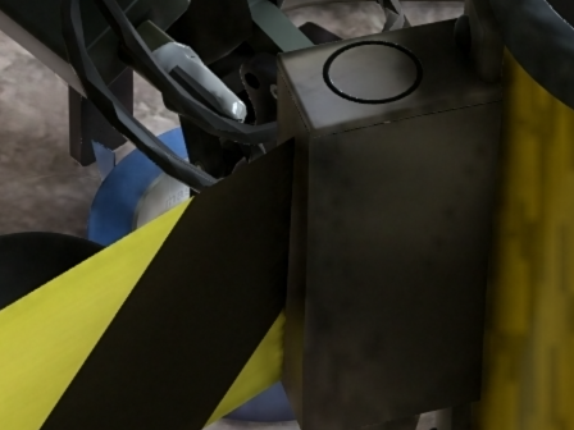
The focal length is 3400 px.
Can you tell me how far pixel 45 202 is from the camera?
107.0cm

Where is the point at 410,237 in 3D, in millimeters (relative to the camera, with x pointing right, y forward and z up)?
(17, 466, -3)

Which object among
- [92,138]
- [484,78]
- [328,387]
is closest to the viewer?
[484,78]

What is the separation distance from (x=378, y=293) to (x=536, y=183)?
0.031 metres

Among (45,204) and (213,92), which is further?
(45,204)

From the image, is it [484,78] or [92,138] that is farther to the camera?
[92,138]

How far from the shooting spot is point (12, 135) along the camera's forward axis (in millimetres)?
1091

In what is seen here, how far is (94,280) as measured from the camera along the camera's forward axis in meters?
0.442

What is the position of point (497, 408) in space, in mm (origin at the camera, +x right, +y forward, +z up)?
(30, 491, -28)

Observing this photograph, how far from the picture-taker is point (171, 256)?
451 millimetres

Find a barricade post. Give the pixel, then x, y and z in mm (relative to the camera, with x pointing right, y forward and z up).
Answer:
[377, 287], at (13, 470, -10)

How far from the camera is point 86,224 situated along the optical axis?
3.490 feet

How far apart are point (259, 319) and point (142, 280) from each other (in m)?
0.030

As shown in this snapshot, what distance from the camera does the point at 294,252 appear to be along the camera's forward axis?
47.0 centimetres

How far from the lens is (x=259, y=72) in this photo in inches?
37.76

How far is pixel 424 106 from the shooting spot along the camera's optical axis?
1.474 feet

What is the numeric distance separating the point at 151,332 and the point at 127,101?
612 millimetres

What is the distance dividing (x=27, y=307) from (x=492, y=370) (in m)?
0.083
